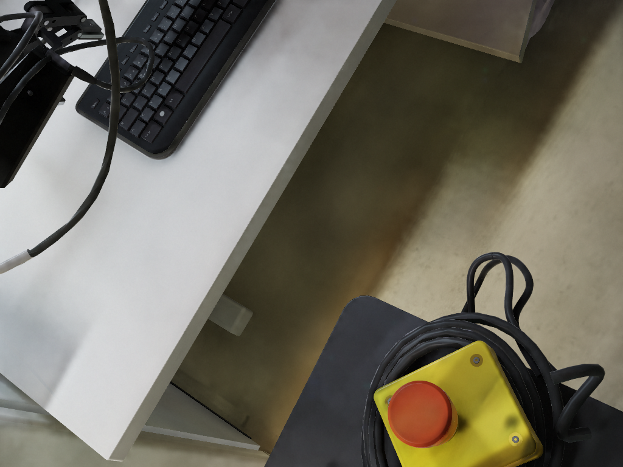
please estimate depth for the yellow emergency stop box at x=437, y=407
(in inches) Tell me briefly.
The camera sees the yellow emergency stop box at x=437, y=407 at a depth of 18.1 inches.
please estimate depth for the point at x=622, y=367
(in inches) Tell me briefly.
The camera sees the point at x=622, y=367 at a depth of 53.2 inches.
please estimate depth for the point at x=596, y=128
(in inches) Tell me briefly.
The camera sees the point at x=596, y=128 at a depth of 59.0 inches.
